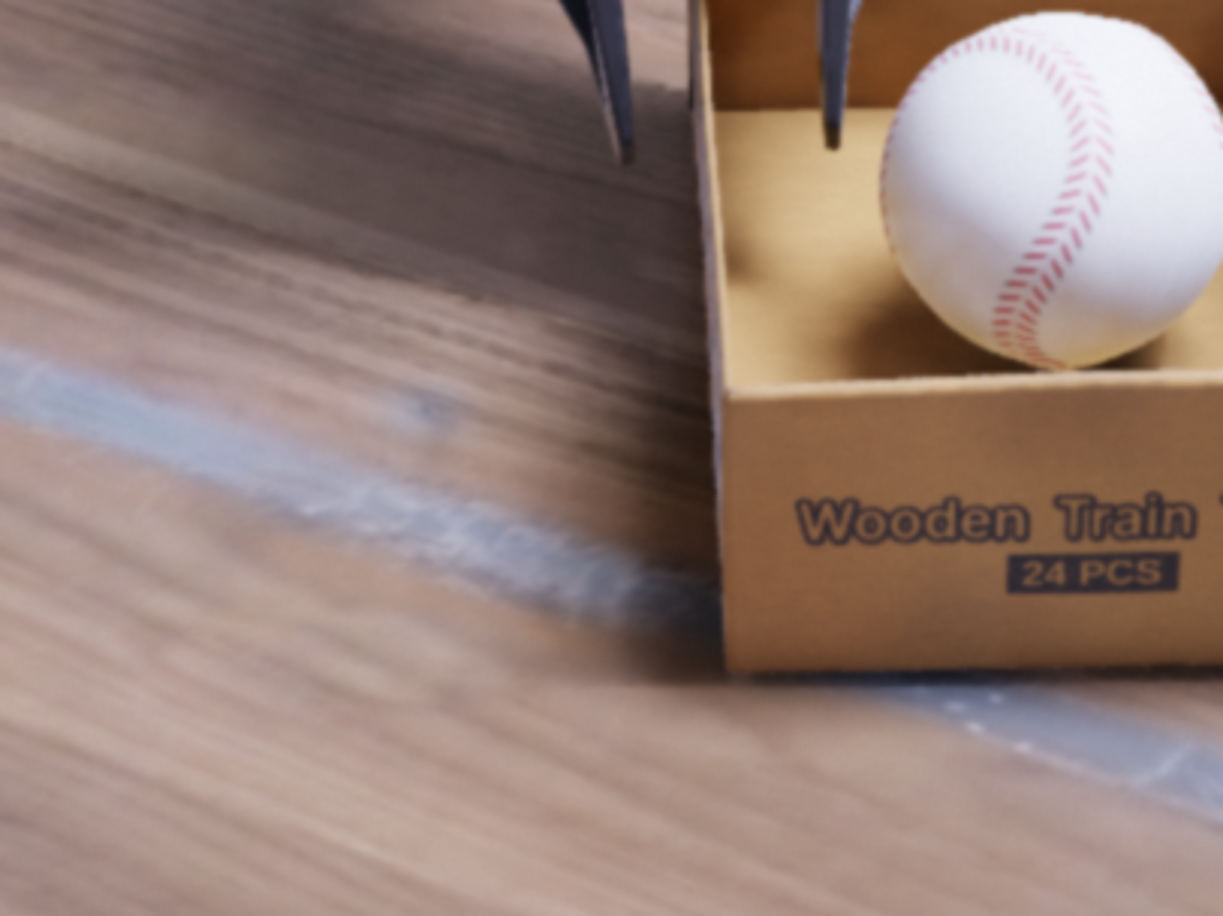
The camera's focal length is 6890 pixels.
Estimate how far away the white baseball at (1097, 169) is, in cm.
138.6
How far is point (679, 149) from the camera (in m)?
1.475
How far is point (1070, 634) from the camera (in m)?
1.313
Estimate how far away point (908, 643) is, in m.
1.313
